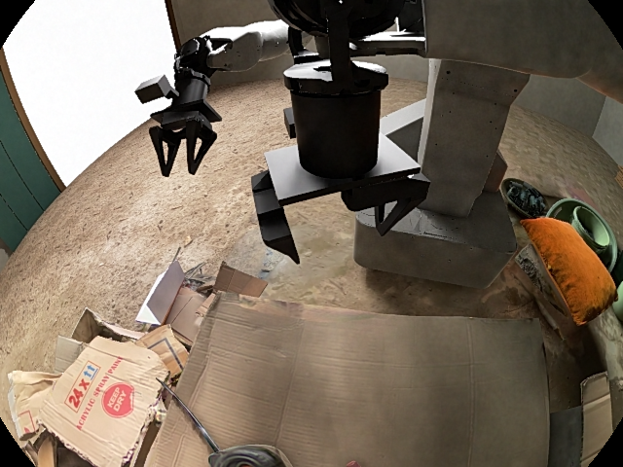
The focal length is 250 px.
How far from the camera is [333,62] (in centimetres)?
9.1

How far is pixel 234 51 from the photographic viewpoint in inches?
13.76

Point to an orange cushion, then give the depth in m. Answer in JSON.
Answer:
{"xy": [568, 271], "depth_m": 0.460}

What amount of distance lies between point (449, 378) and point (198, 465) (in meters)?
0.28

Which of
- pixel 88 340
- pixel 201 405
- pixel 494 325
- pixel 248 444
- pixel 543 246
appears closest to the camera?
pixel 248 444

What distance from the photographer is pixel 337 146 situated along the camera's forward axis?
0.14 metres

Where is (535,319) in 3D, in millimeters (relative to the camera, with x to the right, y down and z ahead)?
(304, 117, 226)

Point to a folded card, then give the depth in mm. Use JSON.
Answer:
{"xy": [152, 307], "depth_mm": 545}

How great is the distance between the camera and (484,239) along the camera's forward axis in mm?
571

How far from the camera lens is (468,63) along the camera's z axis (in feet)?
1.03

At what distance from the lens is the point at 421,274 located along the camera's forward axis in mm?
714

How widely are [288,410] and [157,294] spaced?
532mm

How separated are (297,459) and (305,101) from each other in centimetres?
29.6

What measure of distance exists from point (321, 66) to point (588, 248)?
1.08 m

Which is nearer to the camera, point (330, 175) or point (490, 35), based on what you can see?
point (490, 35)

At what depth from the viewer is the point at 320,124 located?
0.13 meters

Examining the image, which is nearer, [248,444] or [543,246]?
[248,444]

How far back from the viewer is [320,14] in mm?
78

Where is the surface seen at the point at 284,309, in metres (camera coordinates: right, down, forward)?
(-0.032, 0.091, 0.288)
